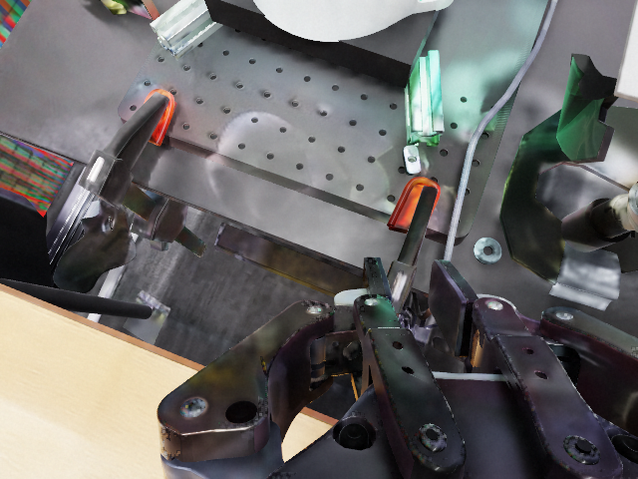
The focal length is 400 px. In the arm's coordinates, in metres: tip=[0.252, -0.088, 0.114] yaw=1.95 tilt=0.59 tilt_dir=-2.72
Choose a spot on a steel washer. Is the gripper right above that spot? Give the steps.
Steel washer: pixel (477, 248)
Where the gripper would land: (381, 301)
Gap right in the picture ≈ 0.078 m
Gap up in the picture ≈ 0.047 m
Picture right, in the arm's axes = (cos(yaw), sin(yaw)) = (cos(1.95), sin(1.95)) = (-0.370, 0.929)
Picture up, in the arm's axes = (-sin(yaw), cos(yaw)) = (-0.929, -0.370)
Move = gap right · picture right + gap up · picture up = 0.078 · (-0.370, 0.929) + 0.047 · (-0.929, -0.370) = (-0.073, 0.055) m
New position = tip + move = (0.252, -0.088) + (-0.073, 0.055) = (0.179, -0.033) m
Distance to move = √((-0.073)² + 0.055²) = 0.091 m
Lined up (within 0.02 m)? 0.091 ≥ 0.02, so no
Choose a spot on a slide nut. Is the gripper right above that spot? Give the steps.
Slide nut: pixel (412, 170)
Where the gripper would land: (381, 301)
Gap right in the picture ≈ 0.025 m
Gap up in the picture ≈ 0.104 m
Picture right, in the arm's axes = (cos(yaw), sin(yaw)) = (cos(1.95), sin(1.95)) = (-0.370, 0.929)
Picture up, in the arm's axes = (-sin(yaw), cos(yaw)) = (-0.929, -0.370)
Move = gap right · picture right + gap up · picture up = 0.025 · (-0.370, 0.929) + 0.104 · (-0.929, -0.370) = (-0.106, -0.015) m
New position = tip + move = (0.252, -0.088) + (-0.106, -0.015) = (0.146, -0.103) m
Distance to move = √((-0.106)² + (-0.015)²) = 0.107 m
Lined up (within 0.02 m)? 0.107 ≥ 0.02, so no
